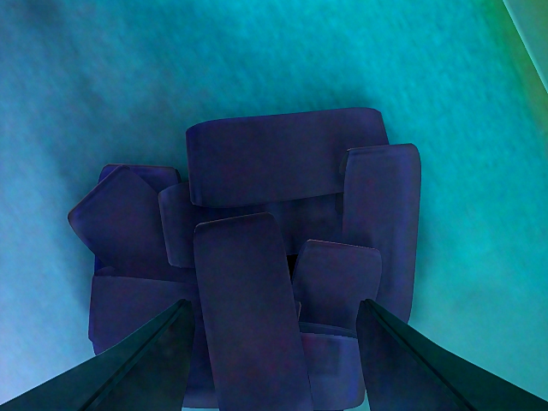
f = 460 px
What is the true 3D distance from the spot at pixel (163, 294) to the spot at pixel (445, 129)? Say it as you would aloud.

Twelve centimetres.

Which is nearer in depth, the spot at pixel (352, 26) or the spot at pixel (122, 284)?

The spot at pixel (122, 284).

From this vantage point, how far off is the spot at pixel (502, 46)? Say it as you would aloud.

Seventeen centimetres.

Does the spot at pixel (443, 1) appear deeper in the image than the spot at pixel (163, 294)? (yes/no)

Yes.

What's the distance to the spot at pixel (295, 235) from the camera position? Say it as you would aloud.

Fifteen centimetres.

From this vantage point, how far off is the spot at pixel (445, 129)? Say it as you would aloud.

Seventeen centimetres.

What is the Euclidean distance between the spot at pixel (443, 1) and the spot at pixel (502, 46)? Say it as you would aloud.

Three centimetres.

